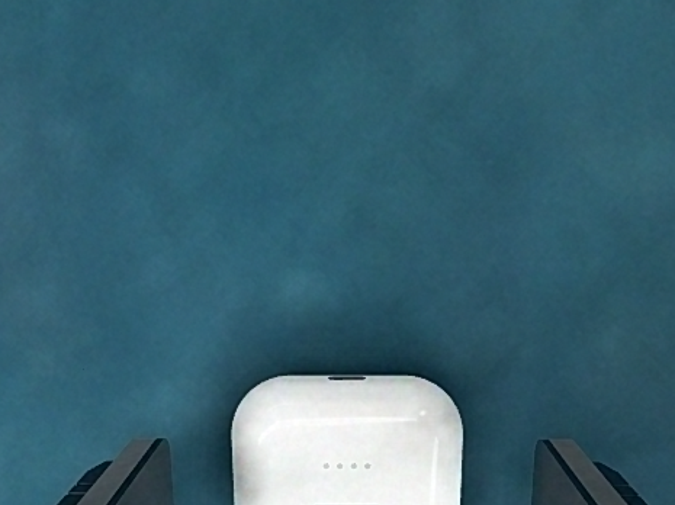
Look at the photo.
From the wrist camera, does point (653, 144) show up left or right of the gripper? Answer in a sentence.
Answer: To center on point (653, 144), the arm must translate right.
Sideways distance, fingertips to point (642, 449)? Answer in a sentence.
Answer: Centering the tool tip on point (642, 449) calls for a sideways translation of 73 millimeters to the right.
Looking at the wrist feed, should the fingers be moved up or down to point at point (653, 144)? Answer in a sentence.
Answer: For the jaws to point directly at point (653, 144), the camera frame direction is up.
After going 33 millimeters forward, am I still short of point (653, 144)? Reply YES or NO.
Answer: NO
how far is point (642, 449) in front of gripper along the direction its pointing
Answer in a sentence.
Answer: Moving straight along its axis, the tool tip reaches the level of point (642, 449) after 19 millimeters.
